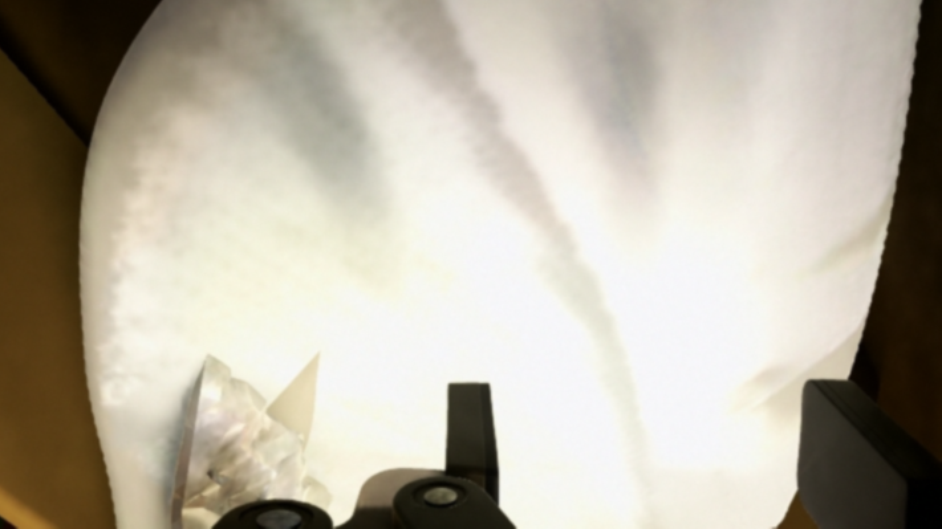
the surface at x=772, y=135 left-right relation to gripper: Right.
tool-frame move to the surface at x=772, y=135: Right: 1.4 inches, up: 1.7 inches, forward: 2.0 inches.
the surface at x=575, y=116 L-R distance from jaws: Left: 0.3 inches.
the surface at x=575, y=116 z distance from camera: 7.7 inches.
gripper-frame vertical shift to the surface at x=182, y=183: Up: 1.4 inches.
